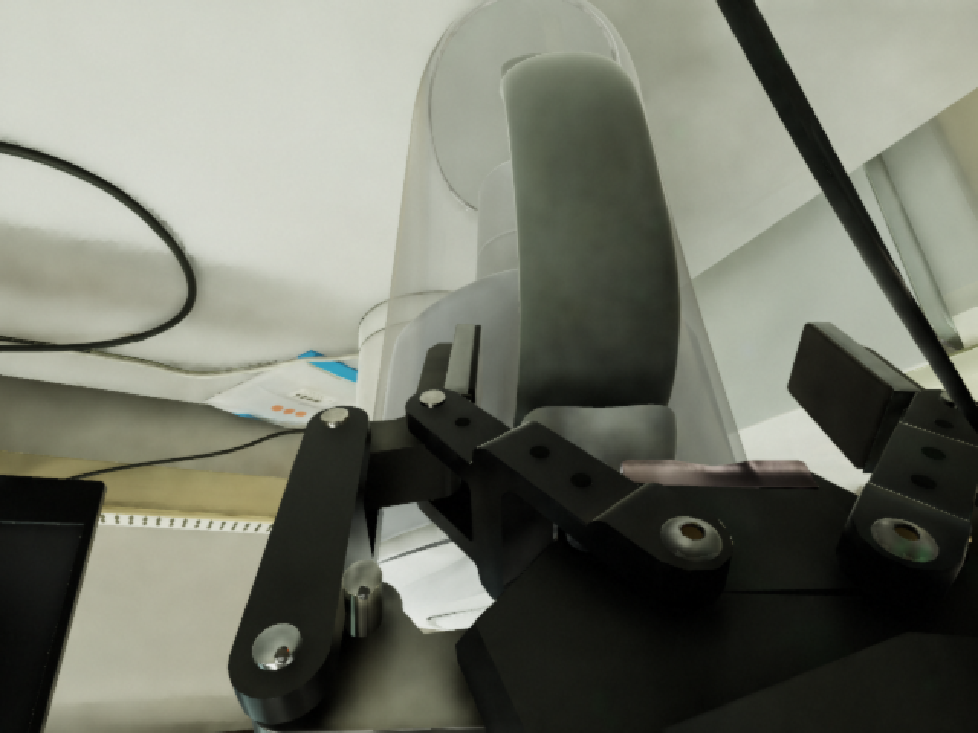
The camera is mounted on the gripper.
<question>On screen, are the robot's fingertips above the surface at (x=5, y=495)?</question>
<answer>yes</answer>
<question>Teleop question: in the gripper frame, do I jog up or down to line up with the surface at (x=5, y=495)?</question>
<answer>down</answer>
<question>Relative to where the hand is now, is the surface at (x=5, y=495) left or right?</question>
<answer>left</answer>
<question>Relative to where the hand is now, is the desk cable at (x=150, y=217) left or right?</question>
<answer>left</answer>
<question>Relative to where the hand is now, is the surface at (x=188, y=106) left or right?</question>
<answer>left</answer>
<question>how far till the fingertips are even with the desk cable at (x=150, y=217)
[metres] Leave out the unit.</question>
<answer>0.224</answer>
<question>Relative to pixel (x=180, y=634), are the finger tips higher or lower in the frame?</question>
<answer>higher</answer>
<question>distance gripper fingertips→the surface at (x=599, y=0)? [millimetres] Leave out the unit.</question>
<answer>187</answer>
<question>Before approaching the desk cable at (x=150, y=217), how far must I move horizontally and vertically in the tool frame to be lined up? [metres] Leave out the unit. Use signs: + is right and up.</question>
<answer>(-0.276, -0.025)</answer>
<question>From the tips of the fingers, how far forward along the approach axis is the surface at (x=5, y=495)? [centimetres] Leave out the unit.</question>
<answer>7.1</answer>
